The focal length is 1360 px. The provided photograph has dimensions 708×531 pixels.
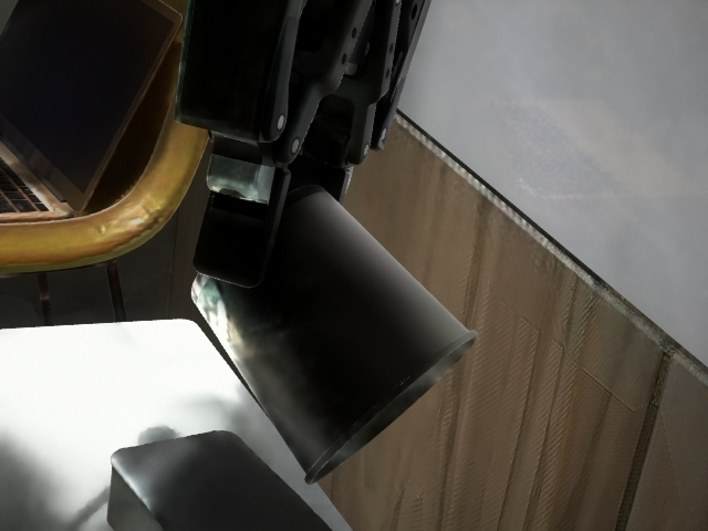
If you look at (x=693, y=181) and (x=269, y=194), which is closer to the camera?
(x=269, y=194)

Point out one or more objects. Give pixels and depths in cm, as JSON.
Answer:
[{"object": "metal cup", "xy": [353, 302], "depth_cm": 40.9}]

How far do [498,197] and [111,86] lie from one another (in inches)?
16.88

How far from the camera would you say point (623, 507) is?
34.47 inches

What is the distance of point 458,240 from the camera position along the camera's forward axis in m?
1.059

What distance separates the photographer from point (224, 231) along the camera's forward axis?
16.15 inches

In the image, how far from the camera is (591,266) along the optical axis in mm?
893

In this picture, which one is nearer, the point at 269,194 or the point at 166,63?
the point at 269,194

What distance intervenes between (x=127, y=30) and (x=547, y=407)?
55.8 cm

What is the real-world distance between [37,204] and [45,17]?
24.6 centimetres

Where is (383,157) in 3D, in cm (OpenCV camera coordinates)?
(2.5, -9.3, 117.6)

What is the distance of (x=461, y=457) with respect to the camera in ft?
3.516

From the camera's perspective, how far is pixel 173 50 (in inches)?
50.16

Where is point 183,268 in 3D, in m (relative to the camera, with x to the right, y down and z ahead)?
(-0.218, 0.004, 1.730)

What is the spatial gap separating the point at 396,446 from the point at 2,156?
1.582 ft

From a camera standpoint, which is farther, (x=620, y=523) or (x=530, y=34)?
(x=530, y=34)

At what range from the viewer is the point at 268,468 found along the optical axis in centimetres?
49.1

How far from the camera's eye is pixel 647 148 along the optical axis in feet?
2.727
